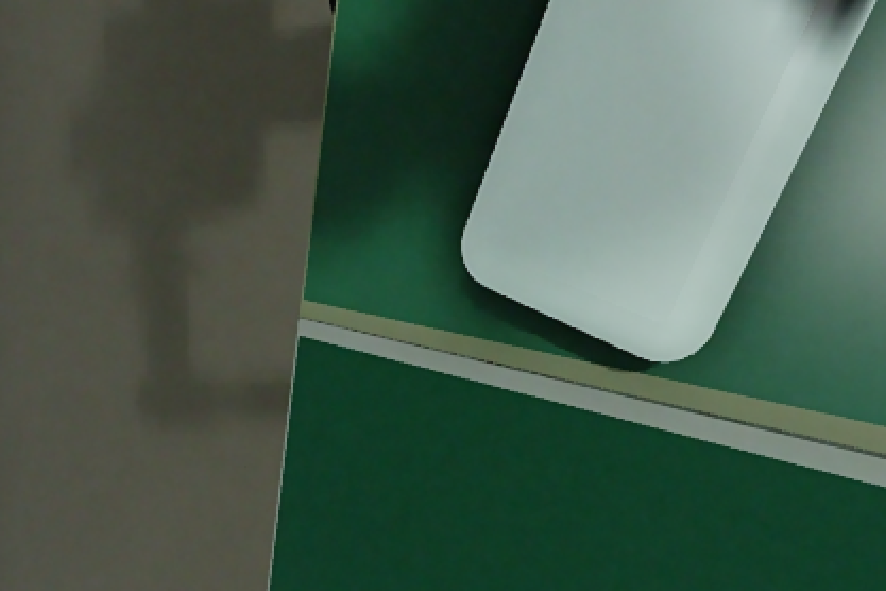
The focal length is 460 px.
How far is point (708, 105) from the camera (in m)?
0.102
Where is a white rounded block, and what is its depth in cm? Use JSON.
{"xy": [687, 26], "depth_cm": 10.3}
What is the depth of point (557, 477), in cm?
15.1
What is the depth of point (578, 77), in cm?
11.3
